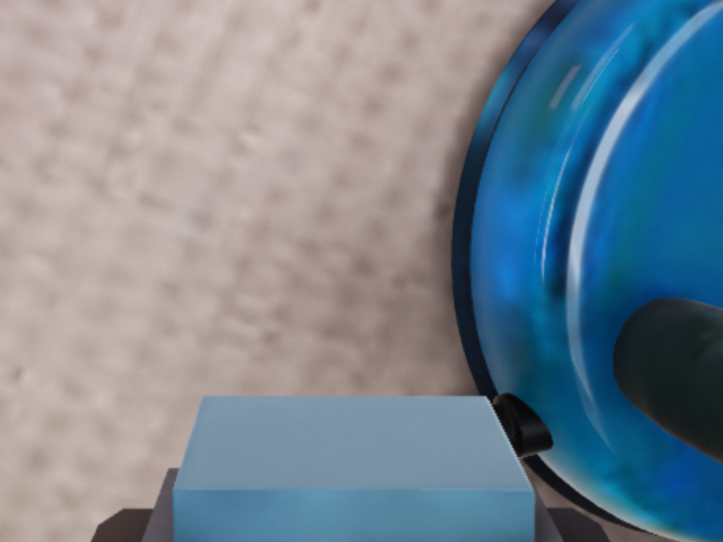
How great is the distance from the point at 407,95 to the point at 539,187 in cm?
3.4

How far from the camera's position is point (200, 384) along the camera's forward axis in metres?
0.262

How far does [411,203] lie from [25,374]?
85 millimetres

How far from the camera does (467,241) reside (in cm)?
27.2

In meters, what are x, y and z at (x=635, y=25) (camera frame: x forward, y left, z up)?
(0.253, -0.053, 0.047)

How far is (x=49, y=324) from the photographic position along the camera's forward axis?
0.249m

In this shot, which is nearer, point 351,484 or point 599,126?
point 351,484

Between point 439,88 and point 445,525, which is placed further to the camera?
point 439,88

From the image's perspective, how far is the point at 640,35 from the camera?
253 millimetres

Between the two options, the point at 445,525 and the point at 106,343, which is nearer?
the point at 445,525

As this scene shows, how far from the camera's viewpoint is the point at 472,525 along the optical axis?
0.127 metres

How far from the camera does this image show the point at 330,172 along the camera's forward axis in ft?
0.863

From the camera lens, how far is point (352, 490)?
0.126 meters

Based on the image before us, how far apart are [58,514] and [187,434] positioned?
30 millimetres

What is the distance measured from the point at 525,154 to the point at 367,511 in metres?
0.142

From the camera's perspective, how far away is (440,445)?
5.53 inches

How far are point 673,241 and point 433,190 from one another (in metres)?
0.049

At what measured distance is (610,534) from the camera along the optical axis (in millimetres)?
303

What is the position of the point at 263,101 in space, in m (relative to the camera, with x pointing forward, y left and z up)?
(0.255, 0.019, 0.034)

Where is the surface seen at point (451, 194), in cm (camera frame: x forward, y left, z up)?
(27.3, -1.9, 1.6)
